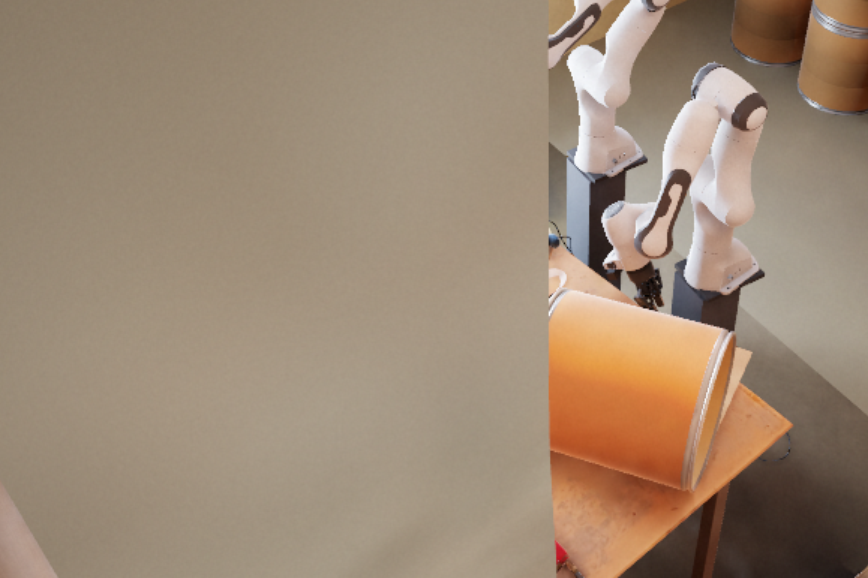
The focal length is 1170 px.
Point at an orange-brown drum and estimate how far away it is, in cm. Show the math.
Pixel: (616, 352)
Edge pixels: (607, 466), (647, 310)
Span in the image = sqrt((647 - 607)^2 + (466 - 310)^2) = 161 px
Actual span: about 38.6 cm
Depth = focal length * actual span / span in the image = 1170 * 38.6 / 161 = 280.5 cm
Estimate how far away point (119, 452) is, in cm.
150.3
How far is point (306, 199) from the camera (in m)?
1.450
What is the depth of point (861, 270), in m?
4.583
